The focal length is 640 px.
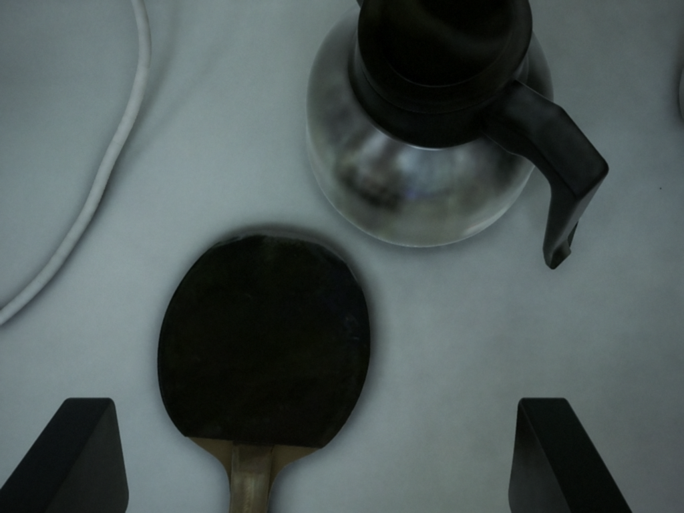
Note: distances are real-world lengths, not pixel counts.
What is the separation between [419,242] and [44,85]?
13.04 inches

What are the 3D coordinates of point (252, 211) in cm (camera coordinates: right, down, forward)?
(-6.9, -3.4, 48.8)

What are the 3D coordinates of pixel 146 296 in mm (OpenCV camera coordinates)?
(-146, 30, 477)

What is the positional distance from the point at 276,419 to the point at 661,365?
0.898 ft

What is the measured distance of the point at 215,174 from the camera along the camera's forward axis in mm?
496

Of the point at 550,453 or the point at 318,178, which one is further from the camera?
the point at 318,178

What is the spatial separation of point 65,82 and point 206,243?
0.183 m

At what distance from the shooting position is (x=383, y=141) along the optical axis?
0.364 meters

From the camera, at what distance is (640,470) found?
17.19 inches

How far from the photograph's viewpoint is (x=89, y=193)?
0.484m

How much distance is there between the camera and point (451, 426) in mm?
448

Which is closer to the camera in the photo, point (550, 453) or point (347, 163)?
point (550, 453)

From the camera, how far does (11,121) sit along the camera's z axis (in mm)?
513

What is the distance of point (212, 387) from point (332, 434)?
0.090 meters

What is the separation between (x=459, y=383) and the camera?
45.4 centimetres

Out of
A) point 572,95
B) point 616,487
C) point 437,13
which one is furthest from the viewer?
point 572,95

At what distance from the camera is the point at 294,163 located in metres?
0.495
